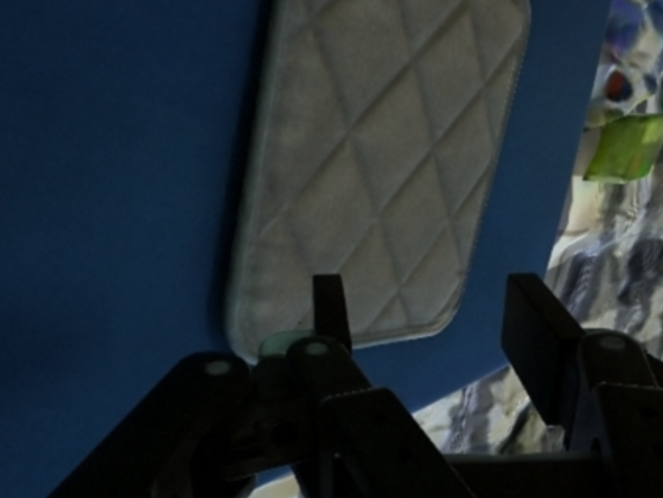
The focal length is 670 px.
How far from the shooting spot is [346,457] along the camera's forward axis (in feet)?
0.310

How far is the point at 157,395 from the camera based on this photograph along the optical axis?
0.360ft

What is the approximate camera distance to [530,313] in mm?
152

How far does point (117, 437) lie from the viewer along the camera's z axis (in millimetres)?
99

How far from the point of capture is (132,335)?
0.812ft

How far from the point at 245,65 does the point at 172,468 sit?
0.623 ft

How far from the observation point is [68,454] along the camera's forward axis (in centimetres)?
23.9

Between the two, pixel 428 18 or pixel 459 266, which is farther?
pixel 459 266

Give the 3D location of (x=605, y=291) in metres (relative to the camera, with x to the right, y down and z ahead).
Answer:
(0.515, 0.080, 1.267)

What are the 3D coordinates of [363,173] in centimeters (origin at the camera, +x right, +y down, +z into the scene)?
(1.5, -3.5, 31.7)

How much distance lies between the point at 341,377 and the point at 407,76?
9.21 inches

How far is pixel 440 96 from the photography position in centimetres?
34.8

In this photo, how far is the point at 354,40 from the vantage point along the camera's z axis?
0.284 meters

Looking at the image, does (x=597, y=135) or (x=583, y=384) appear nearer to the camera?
(x=583, y=384)

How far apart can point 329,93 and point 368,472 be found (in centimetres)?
21.5

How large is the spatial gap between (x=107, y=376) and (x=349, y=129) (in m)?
0.146

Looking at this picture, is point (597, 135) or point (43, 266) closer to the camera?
point (43, 266)
